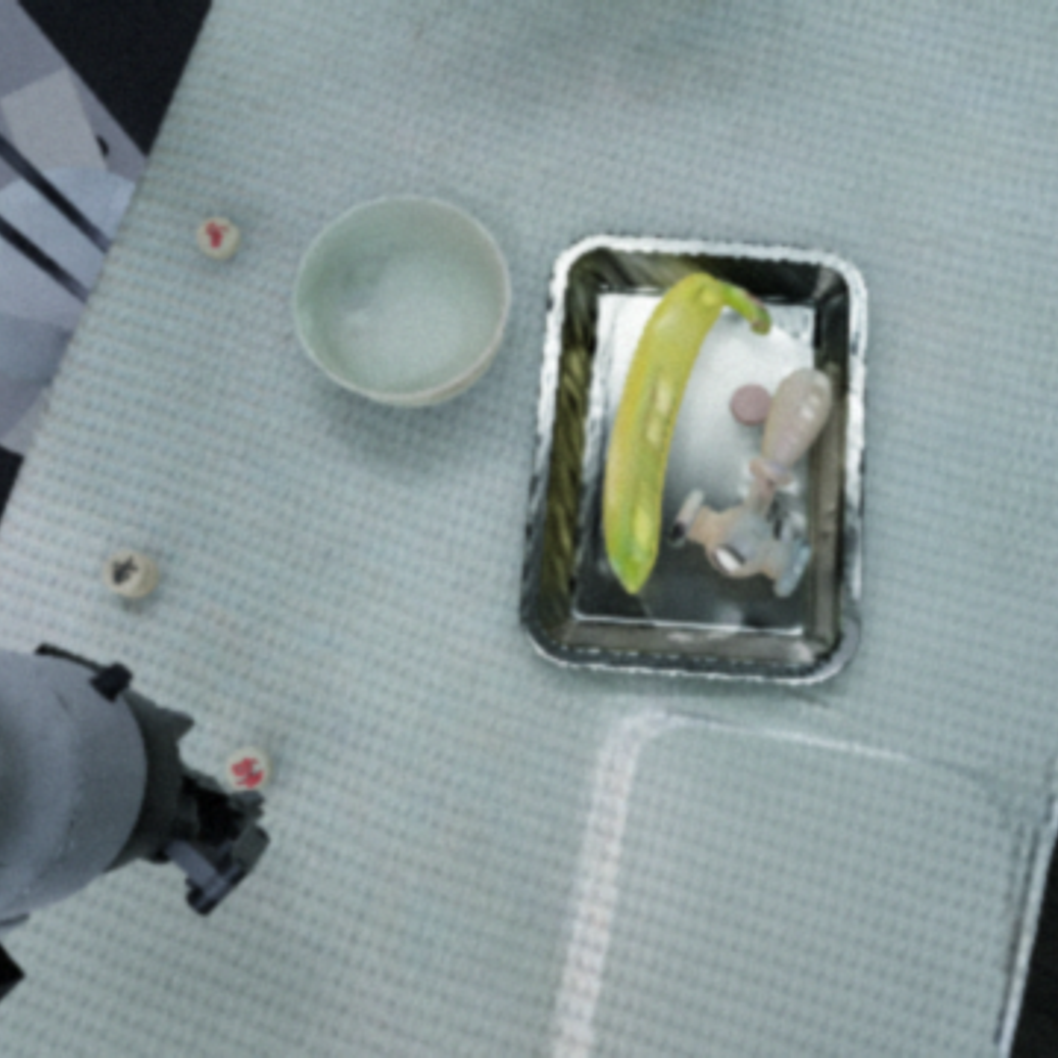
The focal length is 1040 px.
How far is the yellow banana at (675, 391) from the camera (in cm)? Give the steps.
True span ~ 16.3 cm
Edges: (605, 531), (730, 285)
Apparent span = sqrt((730 - 605)**2 + (531 - 285)**2) = 276 px
Distance from the camera = focal length * true span / apparent span = 1040 * 16.3 / 276 = 61.4 cm
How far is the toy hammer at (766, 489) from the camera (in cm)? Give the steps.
True span ~ 12.7 cm
Edges: (725, 572), (823, 376)
Apparent span = sqrt((823 - 725)**2 + (572 - 376)**2) = 219 px
Distance from the camera = focal length * true span / apparent span = 1040 * 12.7 / 219 = 60.3 cm
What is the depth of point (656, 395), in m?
0.586
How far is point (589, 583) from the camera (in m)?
0.600
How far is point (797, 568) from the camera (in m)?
0.564
